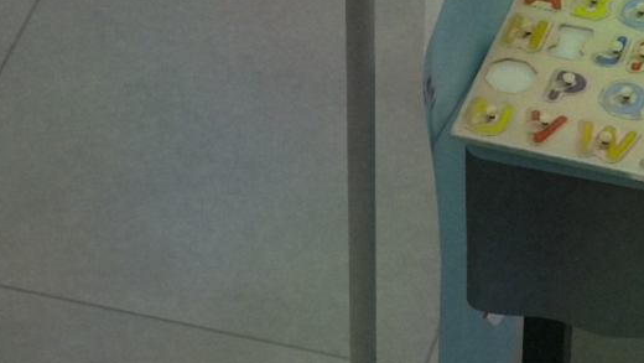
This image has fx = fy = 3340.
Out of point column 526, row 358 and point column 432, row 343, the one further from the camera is point column 432, row 343.
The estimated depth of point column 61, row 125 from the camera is 12.6ft.
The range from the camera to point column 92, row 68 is 12.8ft.
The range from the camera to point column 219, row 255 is 12.1ft.
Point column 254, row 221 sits 12.2ft from the camera.
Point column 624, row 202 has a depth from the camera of 9.1ft.
